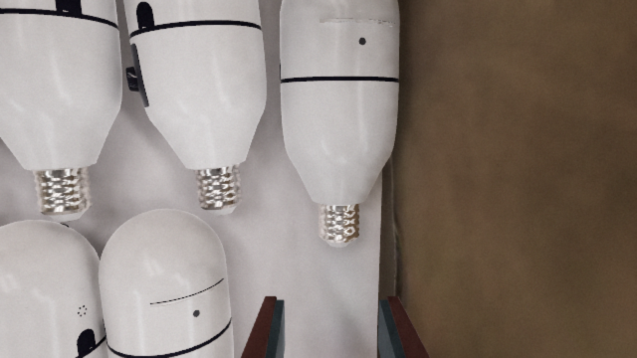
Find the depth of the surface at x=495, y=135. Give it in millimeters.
192mm

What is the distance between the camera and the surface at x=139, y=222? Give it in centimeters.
22.5cm

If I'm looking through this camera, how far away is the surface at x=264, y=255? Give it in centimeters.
28.6cm

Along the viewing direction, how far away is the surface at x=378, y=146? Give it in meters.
0.232m

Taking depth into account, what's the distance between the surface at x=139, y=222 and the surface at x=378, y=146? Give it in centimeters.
12.8cm

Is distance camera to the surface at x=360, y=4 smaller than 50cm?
yes

